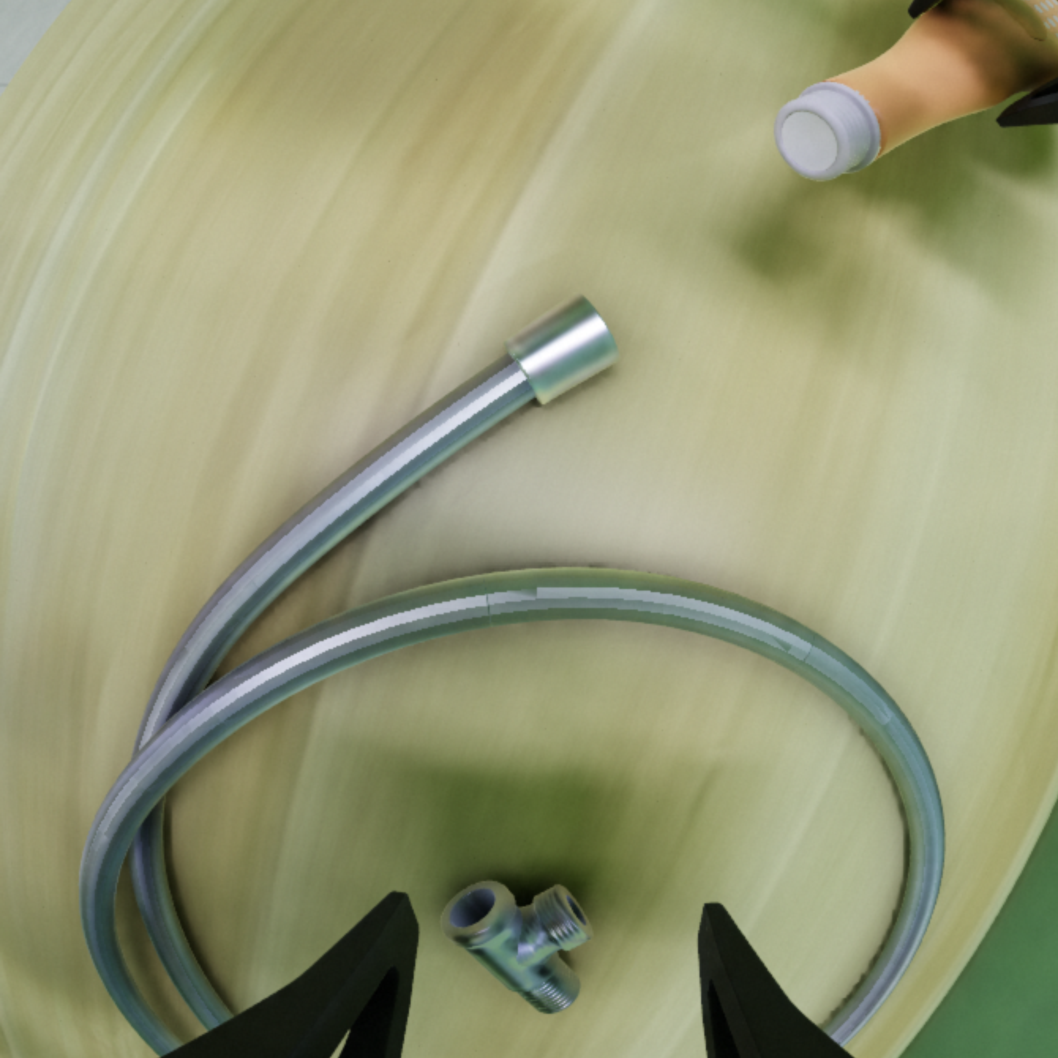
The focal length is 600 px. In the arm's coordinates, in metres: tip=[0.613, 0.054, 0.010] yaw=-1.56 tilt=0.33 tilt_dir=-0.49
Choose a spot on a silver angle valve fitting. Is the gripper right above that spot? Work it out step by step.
Silver angle valve fitting: pixel (504, 948)
Going straight down, the gripper lands at: (533, 761)
Gap right in the picture ~ -0.013 m
Gap up in the picture ~ -0.058 m
Picture right, in the arm's axes = (cos(yaw), sin(yaw)) = (cos(-1.56), sin(-1.56)) = (0.011, -1.000)
Picture up, in the arm's axes = (-sin(yaw), cos(yaw)) = (1.000, 0.011)
Move = gap right * picture right + gap up * picture up = -0.013 * (0.011, -1.000) + (-0.058) * (1.000, 0.011) = (-0.058, 0.012) m
Goal = tip + move = (0.613, 0.054) + (-0.058, 0.012) = (0.555, 0.066) m
Length of the move = sqrt((-0.058)**2 + 0.012**2) = 0.059 m
Lined up (within 0.02 m)? 0.059 >= 0.02, so no
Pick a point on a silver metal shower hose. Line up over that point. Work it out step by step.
Silver metal shower hose: pixel (638, 597)
Going straight down, the gripper lands at: (533, 761)
Gap right in the picture ~ 0.030 m
Gap up in the picture ~ 0.055 m
Picture right, in the arm's axes = (cos(yaw), sin(yaw)) = (cos(-1.56), sin(-1.56)) = (0.011, -1.000)
Picture up, in the arm's axes = (-sin(yaw), cos(yaw)) = (1.000, 0.011)
Move = gap right * picture right + gap up * picture up = 0.030 * (0.011, -1.000) + 0.055 * (1.000, 0.011) = (0.055, -0.029) m
Goal = tip + move = (0.613, 0.054) + (0.055, -0.029) = (0.668, 0.025) m
Length of the move = sqrt(0.055**2 + (-0.029)**2) = 0.062 m
Lined up before moving (within 0.02 m)? 0.062 >= 0.02, so no
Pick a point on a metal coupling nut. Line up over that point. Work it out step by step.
Metal coupling nut: pixel (556, 333)
Going straight down, the gripper lands at: (533, 761)
Gap right in the picture ~ 0.005 m
Gap up in the picture ~ 0.125 m
Picture right, in the arm's axes = (cos(yaw), sin(yaw)) = (cos(-1.56), sin(-1.56)) = (0.011, -1.000)
Picture up, in the arm's axes = (-sin(yaw), cos(yaw)) = (1.000, 0.011)
Move = gap right * picture right + gap up * picture up = 0.005 * (0.011, -1.000) + 0.125 * (1.000, 0.011) = (0.125, -0.004) m
Goal = tip + move = (0.613, 0.054) + (0.125, -0.004) = (0.738, 0.050) m
Length of the move = sqrt(0.125**2 + (-0.004)**2) = 0.125 m
Lined up before moving (within 0.02 m)? 0.125 >= 0.02, so no
